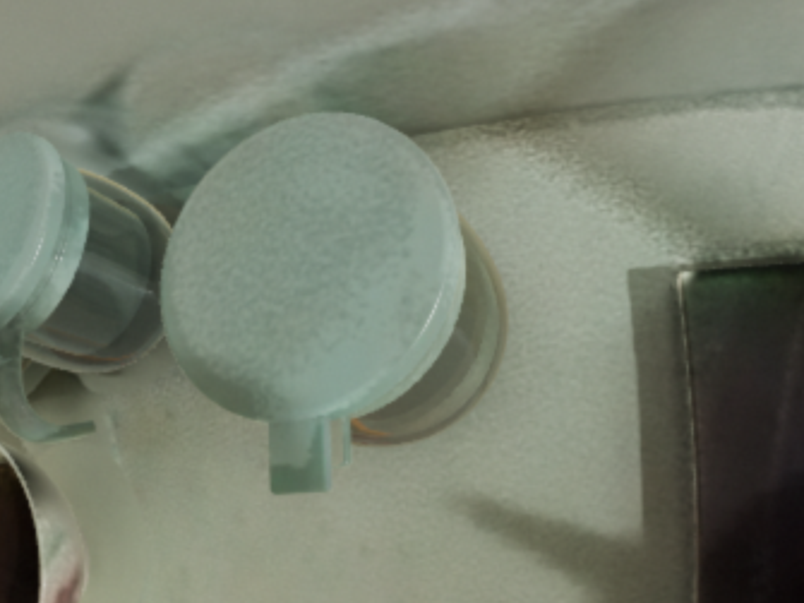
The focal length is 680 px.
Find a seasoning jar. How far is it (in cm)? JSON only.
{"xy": [402, 327], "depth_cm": 15.5}
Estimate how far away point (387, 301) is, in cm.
15.8
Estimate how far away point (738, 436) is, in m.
0.192
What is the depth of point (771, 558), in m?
0.180
